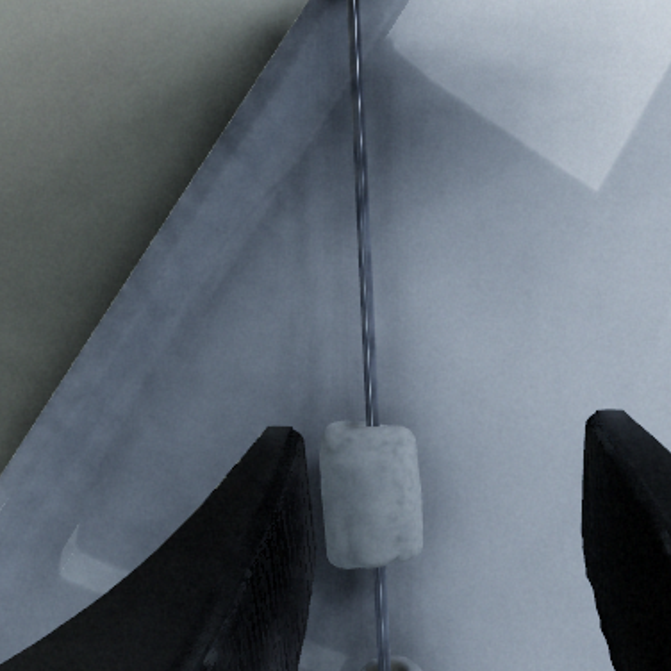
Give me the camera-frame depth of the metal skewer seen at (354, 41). ~15.8 cm
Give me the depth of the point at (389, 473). ~15.4 cm
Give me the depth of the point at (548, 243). ~18.5 cm
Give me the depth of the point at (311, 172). ~18.3 cm
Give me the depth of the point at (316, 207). ~18.3 cm
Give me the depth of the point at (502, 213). ~18.4 cm
